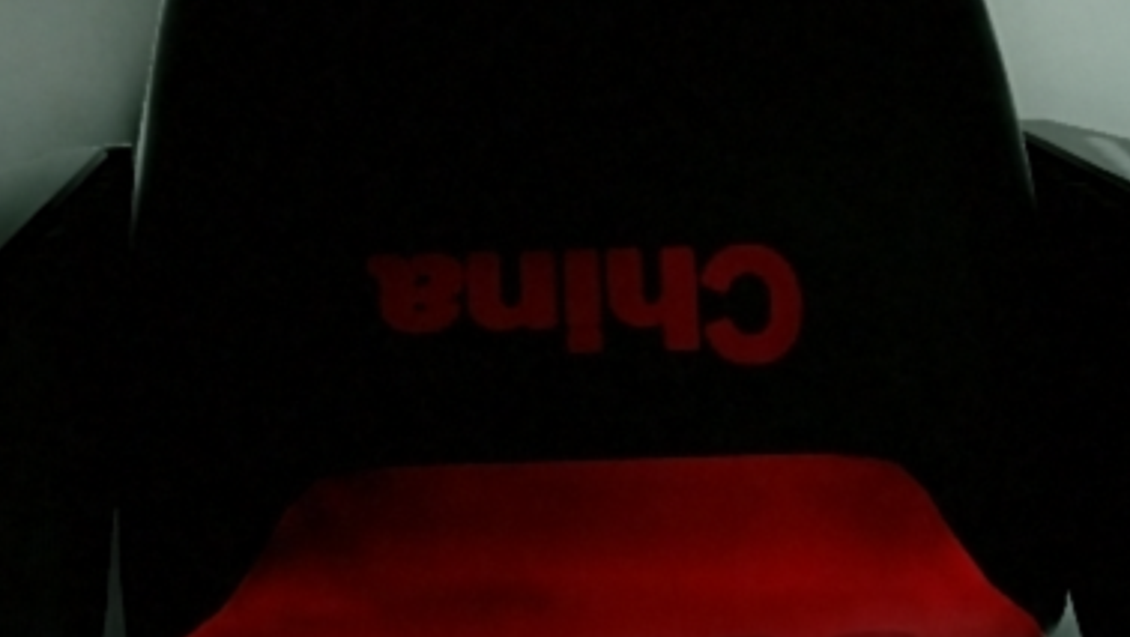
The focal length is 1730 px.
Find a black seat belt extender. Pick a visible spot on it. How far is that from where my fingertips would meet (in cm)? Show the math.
Where the fingertips would meet: at (565, 179), depth ≈ 11.1 cm
Black seat belt extender: at (757, 255), depth ≈ 8.5 cm
Ahead = object depth - fingertip depth = 8.5 - 11.1 = -2.6 cm
Right of the fingertips ≈ 0.9 cm
Down from the fingertips ≈ 0.3 cm
Total distance = √(ahead² + right² + down²) = √((-2.6)² + 0.9² + 0.3²) = 2.8 cm
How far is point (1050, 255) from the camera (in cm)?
9.5
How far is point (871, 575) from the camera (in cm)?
8.5
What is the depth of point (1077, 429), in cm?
9.2
